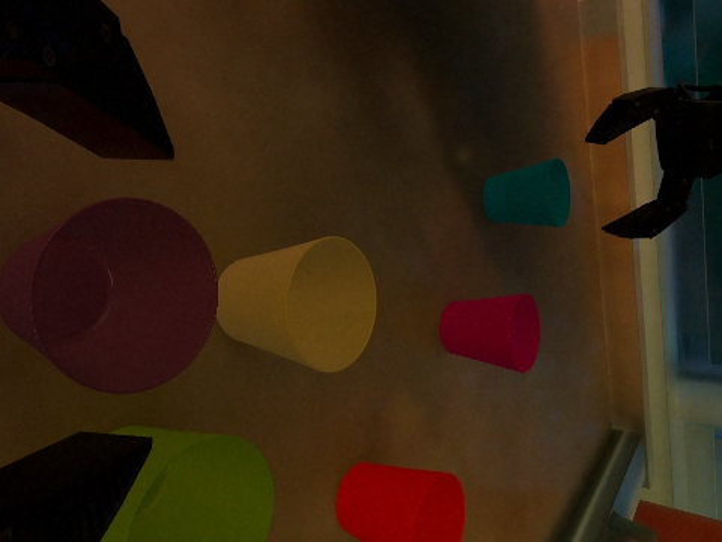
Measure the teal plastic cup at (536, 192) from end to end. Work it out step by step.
Real span: about 10.8 cm
Edge pixels: (483, 192), (570, 192)
Span in pixels = 570 - 483 = 87 px
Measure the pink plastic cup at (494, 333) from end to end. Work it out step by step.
Real span: about 10.9 cm
Edge pixels: (439, 333), (539, 333)
Span in pixels = 539 - 439 = 100 px
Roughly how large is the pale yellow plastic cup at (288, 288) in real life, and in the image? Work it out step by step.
Real span: about 10.1 cm
Edge pixels: (228, 266), (374, 320)
Span in pixels = sqrt((374 - 228)^2 + (320 - 266)^2) = 156 px
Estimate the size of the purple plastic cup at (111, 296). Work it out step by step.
Real span: about 9.2 cm
Edge pixels: (49, 359), (187, 221)
Span in pixels = sqrt((187 - 49)^2 + (359 - 221)^2) = 195 px
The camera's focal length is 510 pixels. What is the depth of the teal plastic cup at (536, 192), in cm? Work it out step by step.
Depth = focal length * real span / span in pixels = 510 * 10.8 / 87 = 63.3 cm
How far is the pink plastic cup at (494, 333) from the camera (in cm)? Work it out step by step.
Depth = focal length * real span / span in pixels = 510 * 10.9 / 100 = 55.6 cm
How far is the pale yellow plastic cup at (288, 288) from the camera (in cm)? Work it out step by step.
Depth = focal length * real span / span in pixels = 510 * 10.1 / 156 = 33.0 cm
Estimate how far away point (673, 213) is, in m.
0.592
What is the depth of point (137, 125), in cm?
16.2
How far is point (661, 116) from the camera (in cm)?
55.5
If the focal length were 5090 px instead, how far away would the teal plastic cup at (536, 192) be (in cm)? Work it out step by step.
Depth = focal length * real span / span in pixels = 5090 * 10.8 / 87 = 631.9 cm
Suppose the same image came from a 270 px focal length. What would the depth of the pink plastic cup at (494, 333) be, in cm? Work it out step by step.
Depth = focal length * real span / span in pixels = 270 * 10.9 / 100 = 29.4 cm
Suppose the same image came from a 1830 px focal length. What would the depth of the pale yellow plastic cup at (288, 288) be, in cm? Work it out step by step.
Depth = focal length * real span / span in pixels = 1830 * 10.1 / 156 = 118.5 cm
